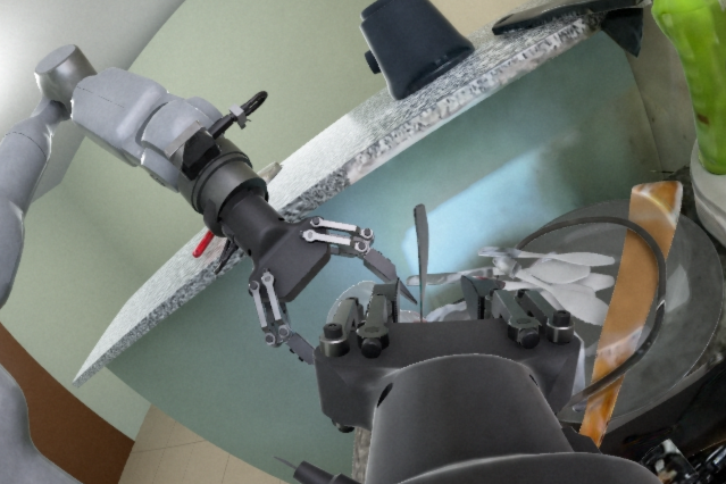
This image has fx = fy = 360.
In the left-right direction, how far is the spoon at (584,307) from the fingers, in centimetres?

Estimate: 14.6 cm right.

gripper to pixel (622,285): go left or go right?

I'd say right.

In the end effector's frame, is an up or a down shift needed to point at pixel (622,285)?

Move the gripper down.

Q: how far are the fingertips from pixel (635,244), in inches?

7.7 in.

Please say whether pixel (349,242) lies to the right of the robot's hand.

No.

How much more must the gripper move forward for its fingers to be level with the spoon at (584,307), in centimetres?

Roughly 6.1 cm.

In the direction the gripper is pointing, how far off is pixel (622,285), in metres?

Approximately 0.030 m.

